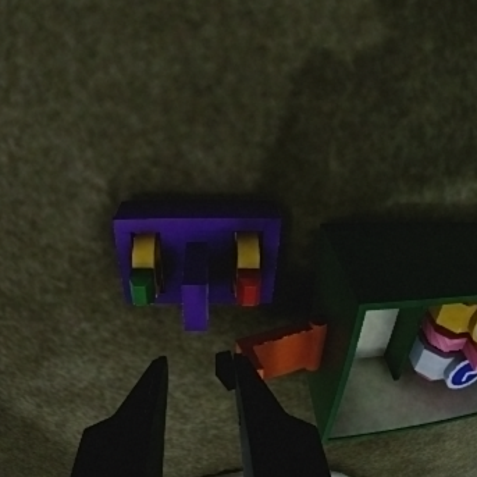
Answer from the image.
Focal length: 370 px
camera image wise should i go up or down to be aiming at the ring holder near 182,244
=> In this camera frame, the fingers aim at the ring holder near 182,244 once they move up.
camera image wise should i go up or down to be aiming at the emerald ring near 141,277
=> In this camera frame, the fingers aim at the emerald ring near 141,277 once they move up.
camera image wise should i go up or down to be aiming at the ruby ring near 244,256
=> In this camera frame, the fingers aim at the ruby ring near 244,256 once they move up.
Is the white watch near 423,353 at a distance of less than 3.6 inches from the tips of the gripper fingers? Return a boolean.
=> False
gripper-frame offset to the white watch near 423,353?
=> Using the gripper's own axes, the move from the fingertips to the white watch near 423,353 is 4.2 inches right, 1.4 inches down and 1.8 inches forward.
